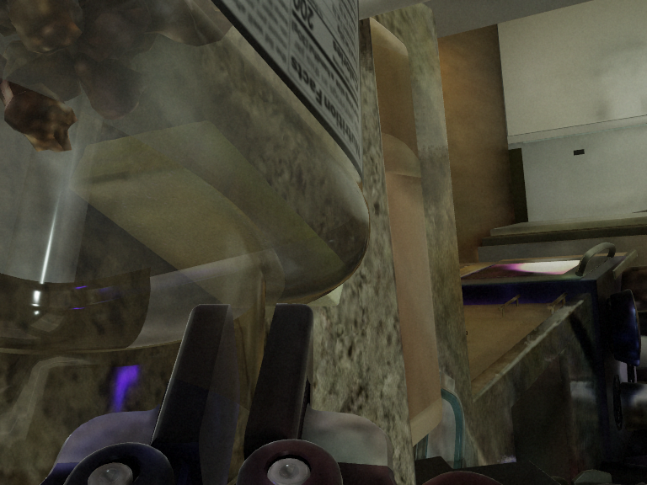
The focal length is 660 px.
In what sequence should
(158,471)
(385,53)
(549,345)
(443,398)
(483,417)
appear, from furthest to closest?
(549,345) → (483,417) → (443,398) → (385,53) → (158,471)

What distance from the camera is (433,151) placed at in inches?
36.67

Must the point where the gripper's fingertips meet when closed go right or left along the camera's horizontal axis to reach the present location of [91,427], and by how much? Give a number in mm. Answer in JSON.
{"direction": "left", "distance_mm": 18}

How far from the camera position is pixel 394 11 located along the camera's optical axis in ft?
2.788

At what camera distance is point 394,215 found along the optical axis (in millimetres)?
761

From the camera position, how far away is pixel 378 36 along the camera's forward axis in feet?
2.491

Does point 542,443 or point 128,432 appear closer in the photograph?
point 128,432

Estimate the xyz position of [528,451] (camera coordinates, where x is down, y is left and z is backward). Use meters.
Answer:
(0.528, -0.517, -1.671)

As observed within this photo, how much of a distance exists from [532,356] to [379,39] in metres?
0.800

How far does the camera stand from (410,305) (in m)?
0.781

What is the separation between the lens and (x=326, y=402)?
42.6cm

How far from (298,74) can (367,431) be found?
0.210ft

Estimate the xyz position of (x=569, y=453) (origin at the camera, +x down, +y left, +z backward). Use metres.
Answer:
(0.515, -0.599, -1.618)

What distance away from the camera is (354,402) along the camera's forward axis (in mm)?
458

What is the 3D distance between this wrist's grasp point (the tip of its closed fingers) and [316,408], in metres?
0.307

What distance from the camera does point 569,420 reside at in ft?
5.284

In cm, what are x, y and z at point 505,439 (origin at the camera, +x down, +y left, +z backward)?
(33.4, -31.0, -112.5)

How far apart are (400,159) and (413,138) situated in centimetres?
5.3

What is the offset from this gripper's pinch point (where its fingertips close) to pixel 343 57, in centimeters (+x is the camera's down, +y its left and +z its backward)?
(-6.0, -1.8, -2.2)

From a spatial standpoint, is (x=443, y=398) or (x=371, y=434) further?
(x=443, y=398)

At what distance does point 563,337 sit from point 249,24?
5.262 feet

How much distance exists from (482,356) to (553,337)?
0.665 ft

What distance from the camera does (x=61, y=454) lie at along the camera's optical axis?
8.5cm

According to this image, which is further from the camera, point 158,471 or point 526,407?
point 526,407

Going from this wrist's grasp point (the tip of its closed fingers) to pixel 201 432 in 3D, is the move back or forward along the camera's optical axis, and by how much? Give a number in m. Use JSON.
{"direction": "back", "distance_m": 0.035}

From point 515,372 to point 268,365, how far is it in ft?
3.879

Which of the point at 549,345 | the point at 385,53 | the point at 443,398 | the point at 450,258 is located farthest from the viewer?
the point at 549,345
